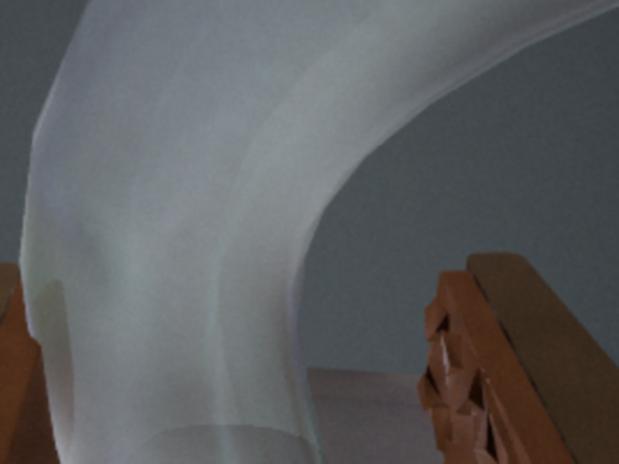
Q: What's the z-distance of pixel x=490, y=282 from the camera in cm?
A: 6.1 cm
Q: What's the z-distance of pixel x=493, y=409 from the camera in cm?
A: 5.1 cm
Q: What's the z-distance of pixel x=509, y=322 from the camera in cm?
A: 5.7 cm
